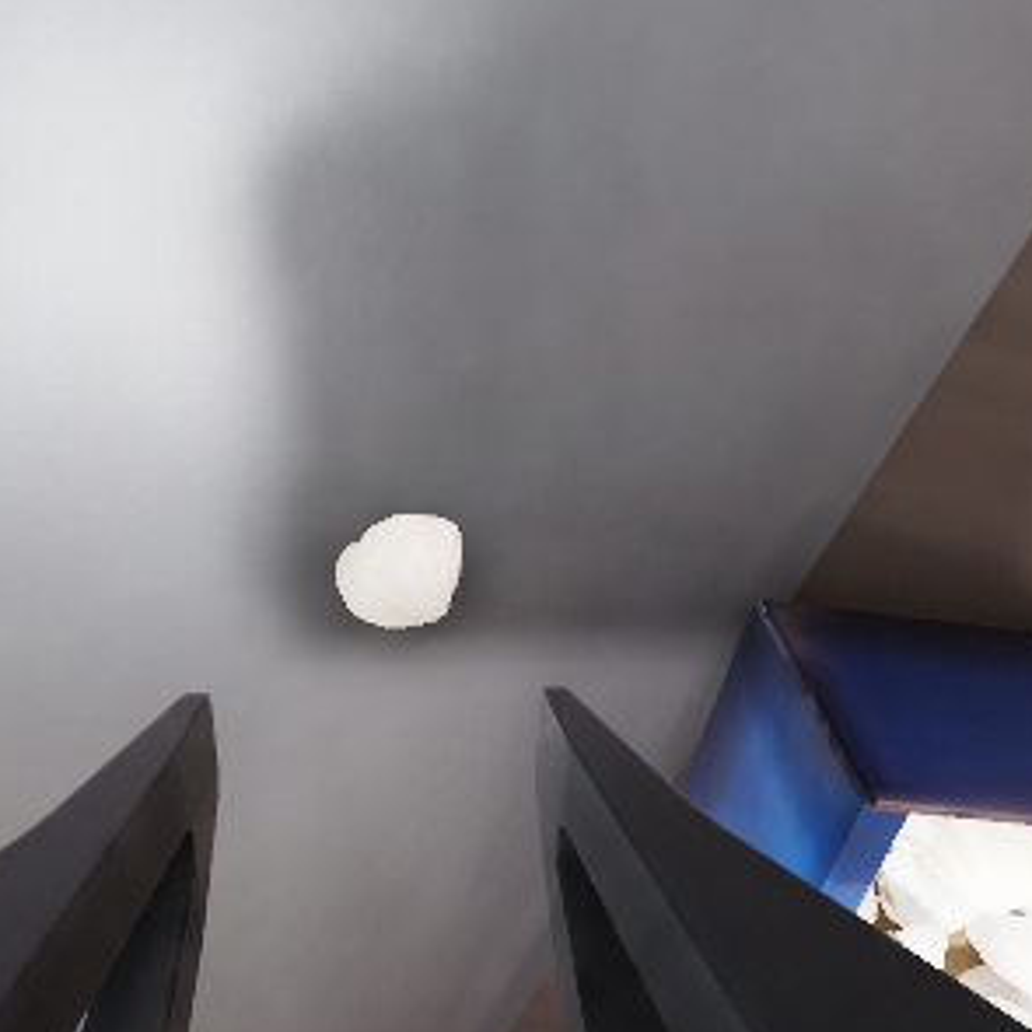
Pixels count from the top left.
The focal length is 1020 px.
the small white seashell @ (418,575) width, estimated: 0.017m
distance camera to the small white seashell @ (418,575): 0.141m
